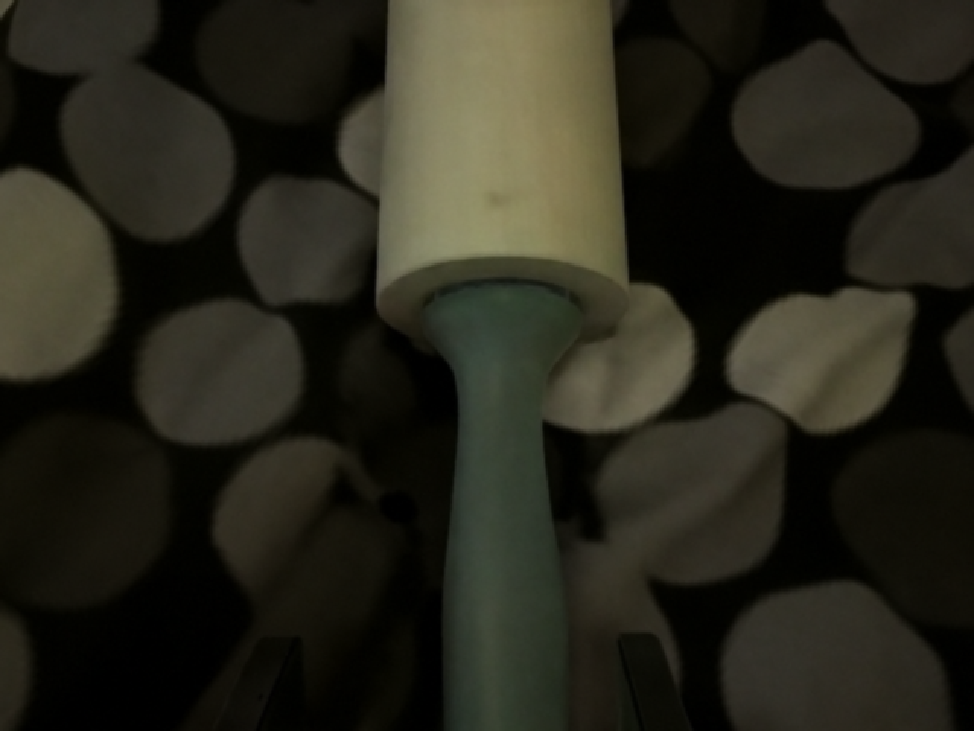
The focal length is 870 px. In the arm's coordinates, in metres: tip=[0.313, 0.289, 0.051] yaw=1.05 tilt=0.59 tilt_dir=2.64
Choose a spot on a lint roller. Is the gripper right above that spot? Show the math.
Lint roller: pixel (452, 274)
Spot straight below the gripper: (467, 677)
Offset right in the image: about -0.003 m
Offset up in the image: about 0.084 m
Image right, in the arm's axes = (cos(yaw), sin(yaw)) = (cos(1.05), sin(1.05)) = (0.498, 0.867)
Image up, in the arm's axes = (-sin(yaw), cos(yaw)) = (-0.867, 0.498)
Move = offset right * image right + offset up * image up = -0.003 * (0.498, 0.867) + 0.084 * (-0.867, 0.498) = (-0.074, 0.039) m
Goal = tip + move = (0.313, 0.289) + (-0.074, 0.039) = (0.239, 0.328) m
Distance to move = sqrt((-0.074)^2 + 0.039^2) = 0.084 m
Lined up (within 0.02 m)? 0.084 >= 0.02, so no
